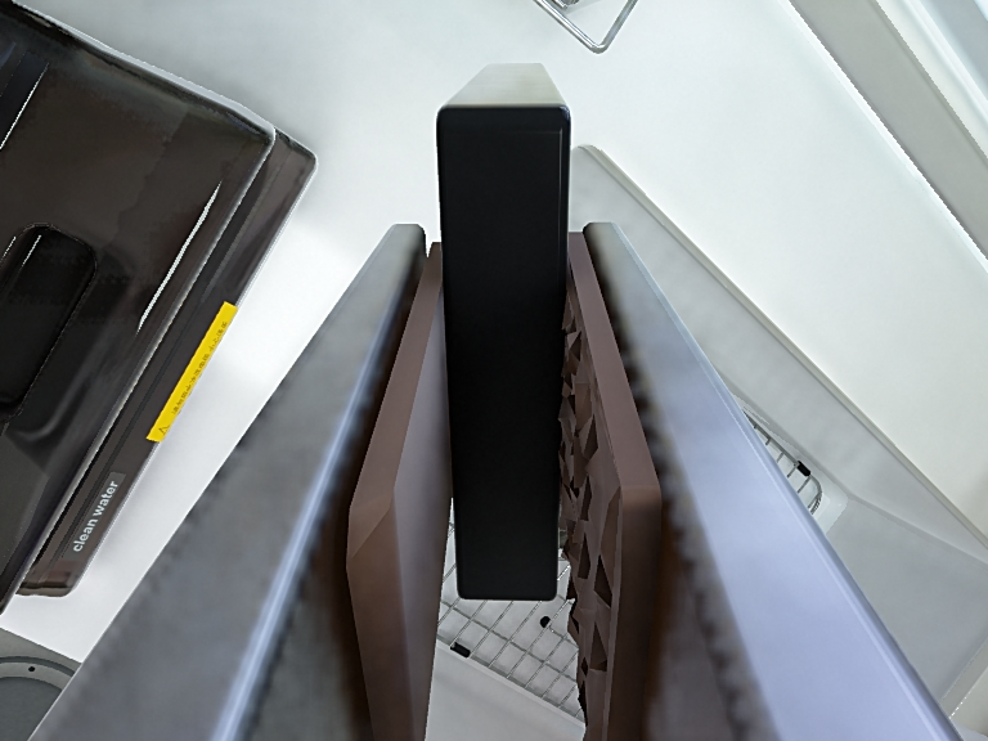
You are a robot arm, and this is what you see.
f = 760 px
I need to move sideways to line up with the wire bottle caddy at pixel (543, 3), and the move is 15 mm right.
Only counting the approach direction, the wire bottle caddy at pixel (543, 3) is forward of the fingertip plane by 298 mm.
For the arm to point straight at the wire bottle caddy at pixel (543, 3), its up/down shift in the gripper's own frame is 31 mm up.
